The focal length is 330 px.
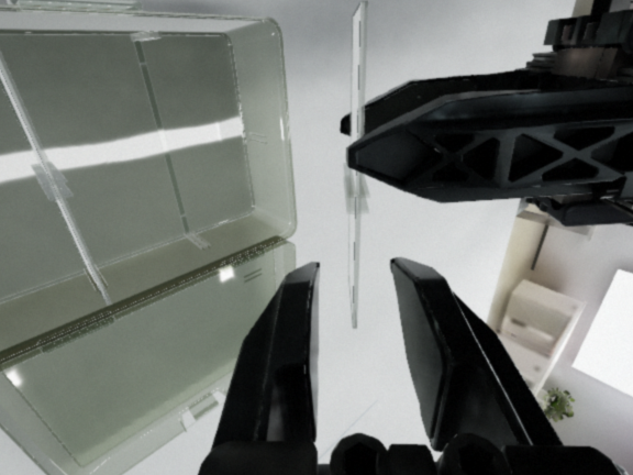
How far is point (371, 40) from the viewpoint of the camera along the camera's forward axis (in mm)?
263

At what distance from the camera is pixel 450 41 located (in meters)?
0.332

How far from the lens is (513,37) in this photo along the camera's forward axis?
0.421m

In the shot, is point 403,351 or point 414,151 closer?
point 414,151

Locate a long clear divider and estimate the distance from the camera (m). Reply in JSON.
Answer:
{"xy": [358, 184], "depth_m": 0.105}

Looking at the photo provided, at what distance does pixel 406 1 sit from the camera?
0.274m

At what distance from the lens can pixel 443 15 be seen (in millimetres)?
312

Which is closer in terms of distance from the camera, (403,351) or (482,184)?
(482,184)

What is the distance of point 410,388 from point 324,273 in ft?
1.365

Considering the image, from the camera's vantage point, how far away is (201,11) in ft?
0.583

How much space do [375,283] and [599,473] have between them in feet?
1.216

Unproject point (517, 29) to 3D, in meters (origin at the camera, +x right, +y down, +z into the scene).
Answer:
(0.252, -0.260, 0.419)

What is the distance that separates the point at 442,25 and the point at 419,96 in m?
0.248

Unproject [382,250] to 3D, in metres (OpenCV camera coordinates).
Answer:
(0.077, 0.015, 0.379)

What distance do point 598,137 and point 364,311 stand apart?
33.4 centimetres

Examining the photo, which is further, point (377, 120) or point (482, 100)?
point (377, 120)

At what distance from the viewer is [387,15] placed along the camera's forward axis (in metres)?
0.266

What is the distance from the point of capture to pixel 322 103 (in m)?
0.251
